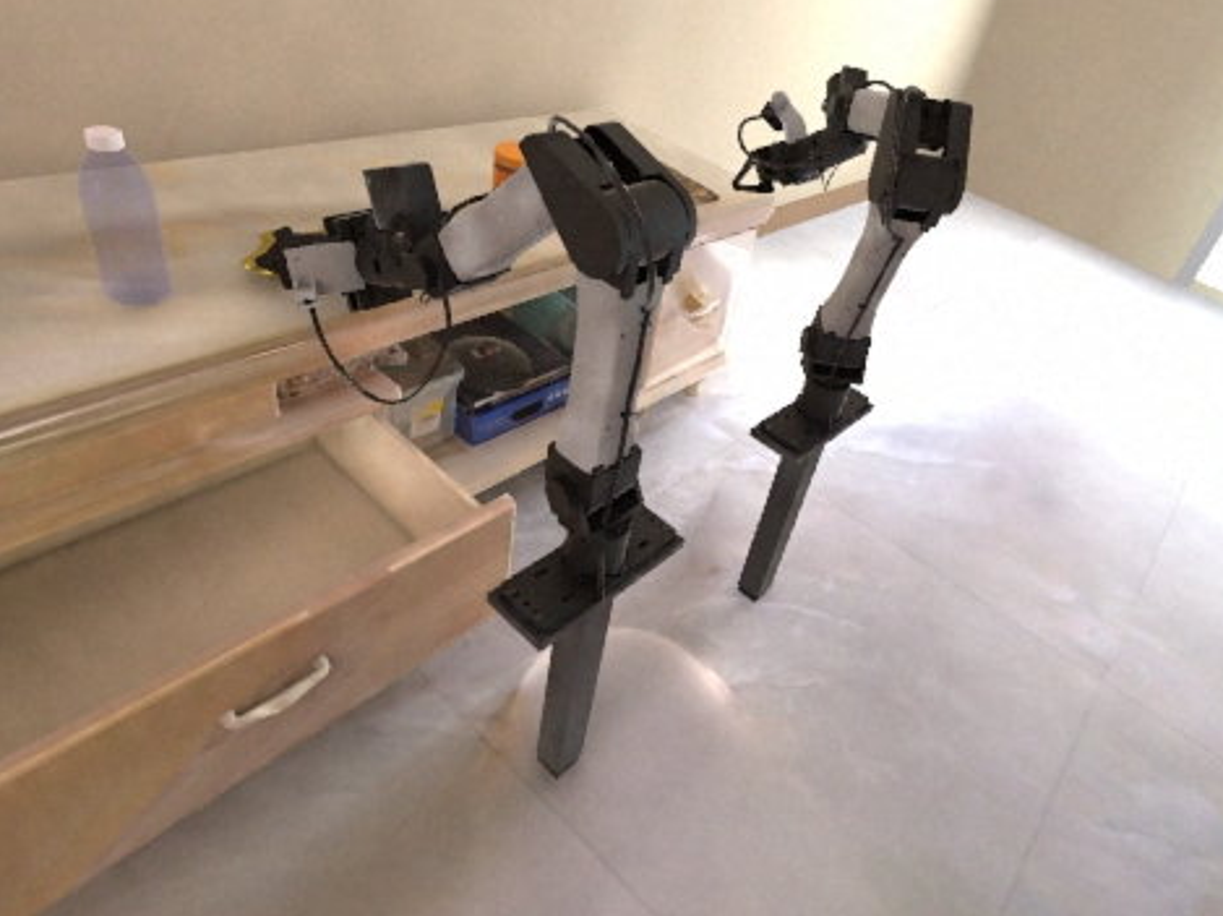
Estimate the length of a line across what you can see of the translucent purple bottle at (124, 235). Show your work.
Real size ≈ 16.4 cm
Edges: (106, 151), (141, 307)
Size in pixels = √((141 − 106)² + (307 − 151)²) = 160 px
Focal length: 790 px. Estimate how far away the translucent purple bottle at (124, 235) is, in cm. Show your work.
Distance = focal length × real size / size in pixels = 790 × 16.4 / 160 = 81.0 cm
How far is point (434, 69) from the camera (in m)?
1.40
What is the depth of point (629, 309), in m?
0.64
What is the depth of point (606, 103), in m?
1.76
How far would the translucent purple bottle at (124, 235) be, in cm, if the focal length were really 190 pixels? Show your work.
Distance = focal length × real size / size in pixels = 190 × 16.4 / 160 = 19.5 cm
